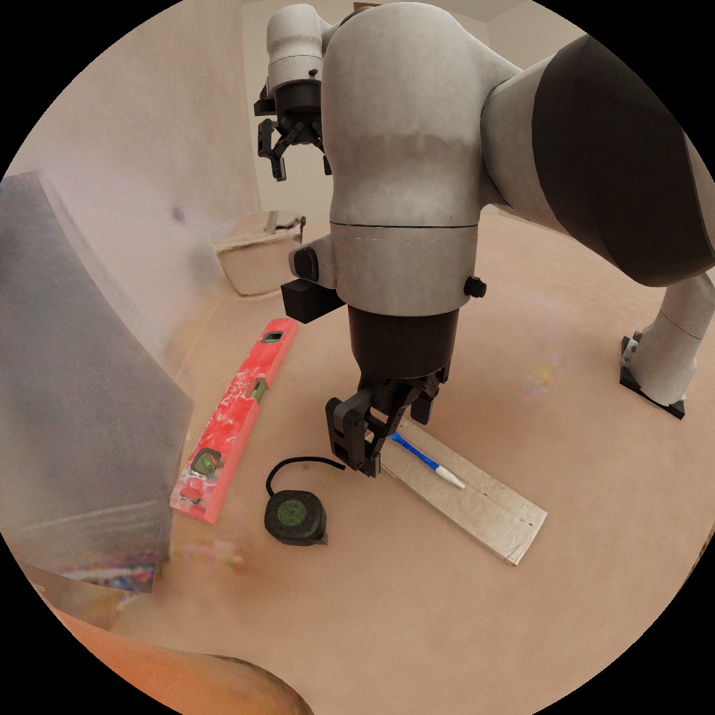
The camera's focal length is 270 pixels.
Camera-to-red spirit level at pixel column 264, row 367 range, in metres?
Around 0.439 meters
What's the distance to the beige rectangular slab at pixel column 490, row 512 from the camera position, in metres?
Around 0.231 meters
Okay, how far behind the spot at pixel column 414, row 260 does the spot at pixel column 445, row 377 sit, in metres?
Around 0.146 meters
I'm wondering how far the red spirit level at pixel column 264, row 367 is from the beige rectangular slab at pixel column 490, row 512. In metres, please.
Around 0.389 meters
Distance between the spot at pixel column 443, row 492 and the black tape measure at pixel column 283, row 519 please
In metres, please.
Around 0.168 meters
What's the camera depth reading for the spot at pixel column 443, row 492, in metres?
Around 0.261 meters
